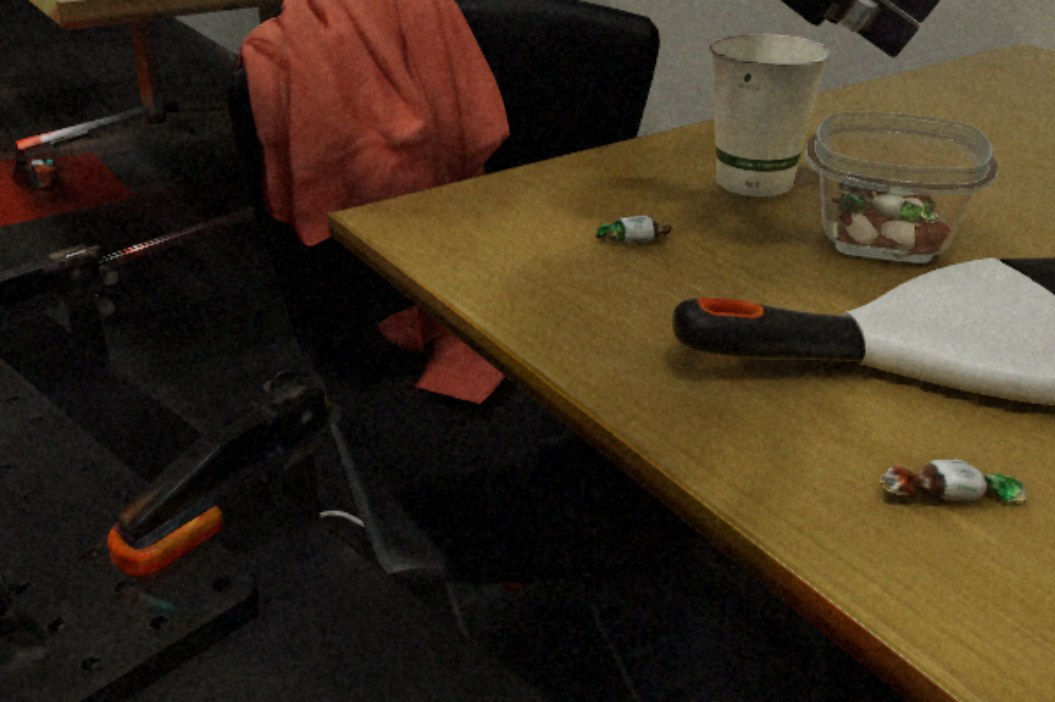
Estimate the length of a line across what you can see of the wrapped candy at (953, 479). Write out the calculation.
Physical size ≈ 6.5 cm
Edge pixels: (881, 476), (1021, 483)
Size in the image = sqrt((1021 - 881)^2 + (483 - 476)^2) = 140 px
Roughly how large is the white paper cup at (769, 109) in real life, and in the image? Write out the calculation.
Physical size ≈ 13.0 cm
Edge pixels: (769, 35), (769, 196)
Size in the image = 196 - 35 = 161 px
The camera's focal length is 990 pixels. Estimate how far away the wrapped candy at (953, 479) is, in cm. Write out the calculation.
Distance = focal length * physical size / size in the image = 990 * 6.5 / 140 = 46.0 cm
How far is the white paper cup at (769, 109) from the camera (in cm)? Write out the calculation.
Distance = focal length * physical size / size in the image = 990 * 13.0 / 161 = 79.9 cm
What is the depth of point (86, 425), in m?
0.479
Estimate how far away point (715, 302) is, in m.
0.543
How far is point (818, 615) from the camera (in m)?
0.411
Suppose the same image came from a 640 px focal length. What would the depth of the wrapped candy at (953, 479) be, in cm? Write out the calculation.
Distance = focal length * physical size / size in the image = 640 * 6.5 / 140 = 29.7 cm
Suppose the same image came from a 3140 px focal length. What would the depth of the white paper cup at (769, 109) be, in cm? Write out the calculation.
Distance = focal length * physical size / size in the image = 3140 * 13.0 / 161 = 253.5 cm
